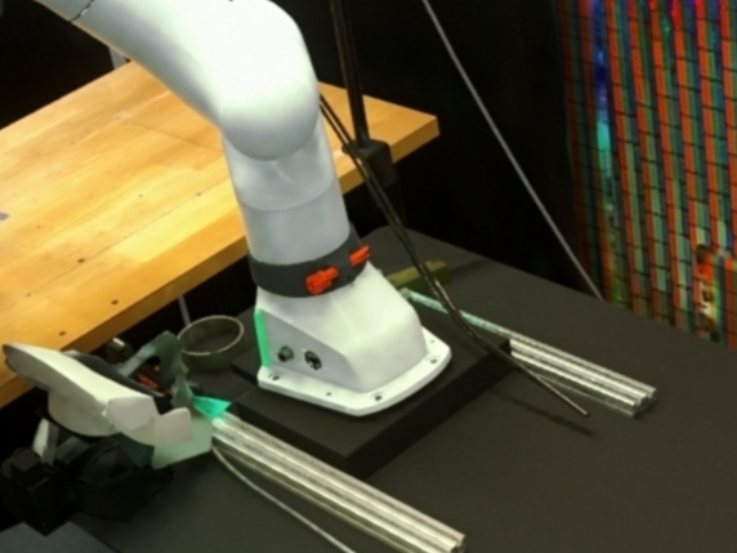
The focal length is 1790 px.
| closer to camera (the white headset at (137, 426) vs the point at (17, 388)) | white headset at (137, 426) |
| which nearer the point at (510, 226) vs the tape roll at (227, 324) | tape roll at (227, 324) |
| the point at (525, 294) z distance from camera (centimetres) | 211 |
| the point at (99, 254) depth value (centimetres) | 233 |
